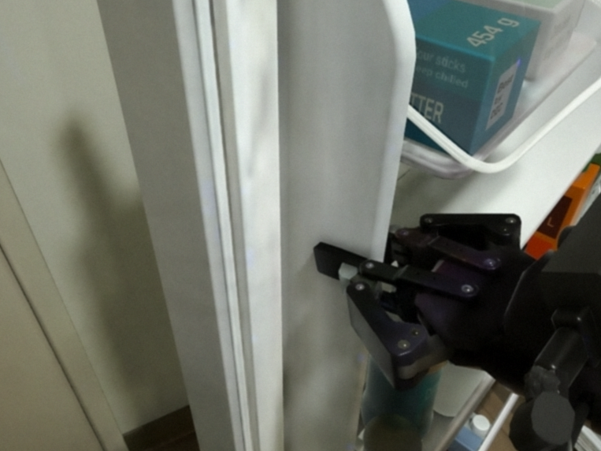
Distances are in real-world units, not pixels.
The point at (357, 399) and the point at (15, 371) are 66.3 cm apart.
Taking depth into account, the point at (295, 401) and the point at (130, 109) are 32.1 cm apart.
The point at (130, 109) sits 29.1 cm from the camera.
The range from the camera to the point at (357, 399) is 43.5 cm.
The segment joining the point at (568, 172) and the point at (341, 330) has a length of 29.2 cm.
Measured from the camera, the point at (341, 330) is 38.7 cm away.
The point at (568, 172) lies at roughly 52.2 cm from the camera.
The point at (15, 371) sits 85.6 cm from the camera.
